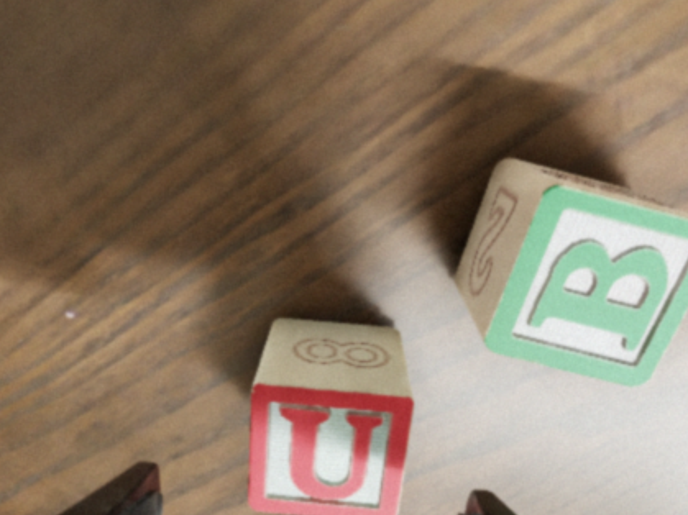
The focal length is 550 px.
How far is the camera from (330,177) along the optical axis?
0.12 meters

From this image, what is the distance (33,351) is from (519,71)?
4.99 inches

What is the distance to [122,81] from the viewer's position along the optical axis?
0.369 feet

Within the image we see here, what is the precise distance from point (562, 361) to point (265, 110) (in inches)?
2.92

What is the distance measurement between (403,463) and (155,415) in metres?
0.07

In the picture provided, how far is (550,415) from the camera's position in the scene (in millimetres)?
135

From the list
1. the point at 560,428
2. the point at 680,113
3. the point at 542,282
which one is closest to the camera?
the point at 542,282

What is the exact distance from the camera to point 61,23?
0.11 m

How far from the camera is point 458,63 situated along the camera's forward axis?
0.365ft

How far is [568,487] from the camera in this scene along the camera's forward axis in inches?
5.58

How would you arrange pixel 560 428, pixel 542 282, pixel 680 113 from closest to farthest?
1. pixel 542 282
2. pixel 680 113
3. pixel 560 428

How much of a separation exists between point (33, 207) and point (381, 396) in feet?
0.28

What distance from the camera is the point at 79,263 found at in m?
0.12

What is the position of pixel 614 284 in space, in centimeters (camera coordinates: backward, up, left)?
(-9.3, -0.5, -4.4)

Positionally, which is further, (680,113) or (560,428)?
(560,428)

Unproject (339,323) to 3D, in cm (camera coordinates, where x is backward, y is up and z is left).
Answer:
(-12.7, -1.6, 0.1)

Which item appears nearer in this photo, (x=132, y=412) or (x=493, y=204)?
(x=493, y=204)

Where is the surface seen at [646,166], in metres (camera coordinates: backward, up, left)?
(-0.117, 0.018, -0.061)

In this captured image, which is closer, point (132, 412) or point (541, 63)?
point (541, 63)

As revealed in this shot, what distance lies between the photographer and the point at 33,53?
4.37 inches

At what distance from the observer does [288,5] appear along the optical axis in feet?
0.35

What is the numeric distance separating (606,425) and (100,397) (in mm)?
125

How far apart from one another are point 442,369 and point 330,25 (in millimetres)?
79
